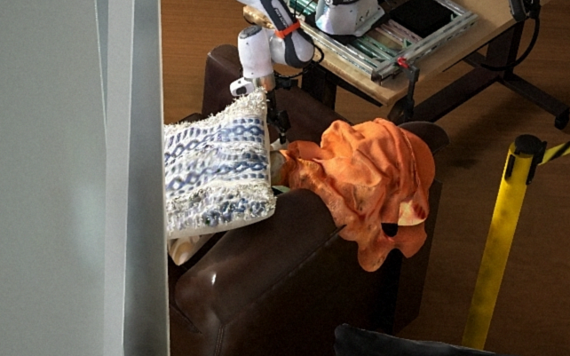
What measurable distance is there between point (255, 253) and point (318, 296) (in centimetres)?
43.5

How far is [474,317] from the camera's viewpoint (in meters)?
3.191

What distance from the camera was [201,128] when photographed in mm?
3030

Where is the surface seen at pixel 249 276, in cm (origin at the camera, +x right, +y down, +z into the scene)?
(-8.5, 23.2, 271.7)

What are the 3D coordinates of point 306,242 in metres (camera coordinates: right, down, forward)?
(0.053, 0.158, 2.811)

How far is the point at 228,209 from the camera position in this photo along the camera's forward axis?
2763 millimetres

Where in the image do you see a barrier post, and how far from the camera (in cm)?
(505, 223), 292.3 cm

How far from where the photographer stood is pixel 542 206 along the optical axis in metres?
4.130

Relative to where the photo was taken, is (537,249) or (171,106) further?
(171,106)

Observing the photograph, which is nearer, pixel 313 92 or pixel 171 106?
pixel 313 92

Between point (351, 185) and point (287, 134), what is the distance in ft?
1.943

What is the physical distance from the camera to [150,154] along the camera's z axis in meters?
2.286

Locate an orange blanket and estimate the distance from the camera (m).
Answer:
[376, 170], 2.900 m

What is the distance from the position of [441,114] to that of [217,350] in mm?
1827

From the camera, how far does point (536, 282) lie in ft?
12.685

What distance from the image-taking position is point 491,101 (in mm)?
4539

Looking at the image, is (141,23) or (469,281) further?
(469,281)

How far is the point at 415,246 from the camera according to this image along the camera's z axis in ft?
9.801

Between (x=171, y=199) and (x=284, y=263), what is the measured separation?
32.2 cm
